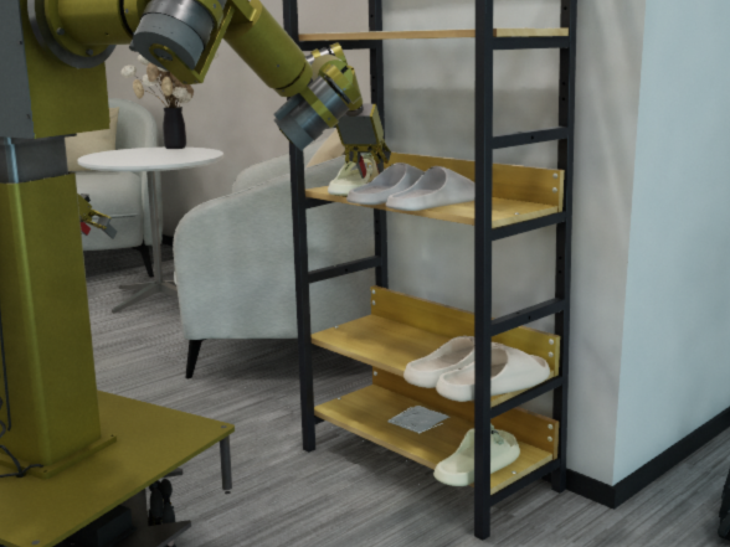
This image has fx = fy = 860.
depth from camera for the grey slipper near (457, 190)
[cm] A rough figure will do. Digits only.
187

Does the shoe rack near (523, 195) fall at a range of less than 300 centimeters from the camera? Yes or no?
Yes.

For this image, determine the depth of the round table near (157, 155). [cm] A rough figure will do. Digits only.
341

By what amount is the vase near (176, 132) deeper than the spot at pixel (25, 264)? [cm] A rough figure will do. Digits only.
213

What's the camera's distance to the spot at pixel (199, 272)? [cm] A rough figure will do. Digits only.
258

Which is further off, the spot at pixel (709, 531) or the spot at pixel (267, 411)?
spot at pixel (267, 411)

